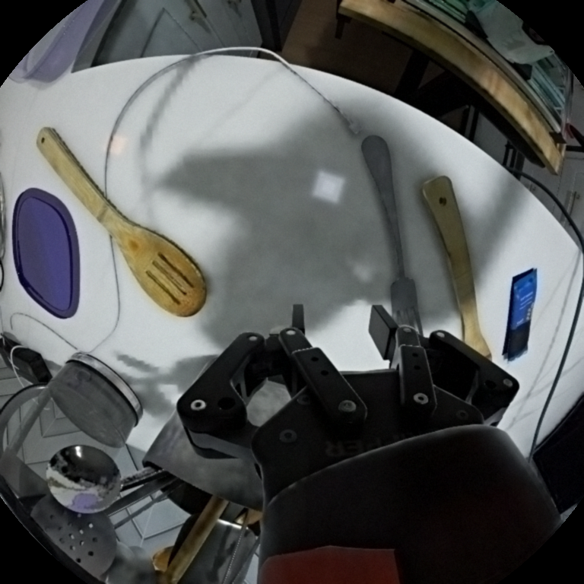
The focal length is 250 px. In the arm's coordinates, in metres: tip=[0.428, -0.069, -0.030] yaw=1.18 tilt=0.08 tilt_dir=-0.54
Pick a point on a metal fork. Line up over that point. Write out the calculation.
Metal fork: pixel (404, 292)
Spot straight below the gripper: (328, 286)
Error right in the picture ~ 0.073 m
Error up in the picture ~ -0.004 m
Picture right, in the arm's axes = (cos(yaw), sin(yaw)) = (cos(1.18), sin(1.18)) = (0.381, 0.925)
Picture up, in the arm's axes = (-sin(yaw), cos(yaw)) = (-0.925, 0.381)
Move = error right * picture right + error up * picture up = 0.073 * (0.381, 0.925) + (-0.004) * (-0.925, 0.381) = (0.032, 0.066) m
New position = tip + move = (0.428, -0.069) + (0.032, 0.066) = (0.460, -0.003) m
Length of the move = sqrt(0.032**2 + 0.066**2) = 0.073 m
Already lined up (within 0.02 m)? 0.073 >= 0.02, so no
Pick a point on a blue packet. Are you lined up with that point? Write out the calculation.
Blue packet: pixel (522, 288)
Spot straight below the gripper: (328, 286)
Error right in the picture ~ 0.240 m
Error up in the picture ~ 0.006 m
Picture right, in the arm's axes = (cos(yaw), sin(yaw)) = (cos(1.18), sin(1.18)) = (0.381, 0.925)
Picture up, in the arm's axes = (-sin(yaw), cos(yaw)) = (-0.925, 0.381)
Move = error right * picture right + error up * picture up = 0.240 * (0.381, 0.925) + 0.006 * (-0.925, 0.381) = (0.086, 0.224) m
New position = tip + move = (0.428, -0.069) + (0.086, 0.224) = (0.514, 0.155) m
Length of the move = sqrt(0.086**2 + 0.224**2) = 0.240 m
Lined up (within 0.02 m)? 0.240 >= 0.02, so no
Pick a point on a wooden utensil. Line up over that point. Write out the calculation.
Wooden utensil: pixel (452, 227)
Spot straight below the gripper: (328, 286)
Error right in the picture ~ 0.109 m
Error up in the picture ~ 0.062 m
Picture right, in the arm's axes = (cos(yaw), sin(yaw)) = (cos(1.18), sin(1.18)) = (0.381, 0.925)
Picture up, in the arm's axes = (-sin(yaw), cos(yaw)) = (-0.925, 0.381)
Move = error right * picture right + error up * picture up = 0.109 * (0.381, 0.925) + 0.062 * (-0.925, 0.381) = (-0.016, 0.124) m
New position = tip + move = (0.428, -0.069) + (-0.016, 0.124) = (0.412, 0.055) m
Length of the move = sqrt((-0.016)**2 + 0.124**2) = 0.125 m
Already lined up (within 0.02 m)? 0.125 >= 0.02, so no
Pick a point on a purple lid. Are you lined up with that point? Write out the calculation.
Purple lid: pixel (52, 261)
Spot straight below the gripper: (328, 286)
Error right in the picture ~ -0.336 m
Error up in the picture ~ 0.034 m
Picture right, in the arm's axes = (cos(yaw), sin(yaw)) = (cos(1.18), sin(1.18)) = (0.381, 0.925)
Picture up, in the arm's axes = (-sin(yaw), cos(yaw)) = (-0.925, 0.381)
Move = error right * picture right + error up * picture up = -0.336 * (0.381, 0.925) + 0.034 * (-0.925, 0.381) = (-0.159, -0.298) m
New position = tip + move = (0.428, -0.069) + (-0.159, -0.298) = (0.269, -0.367) m
Length of the move = sqrt((-0.159)**2 + (-0.298)**2) = 0.338 m
Lined up (within 0.02 m)? 0.338 >= 0.02, so no
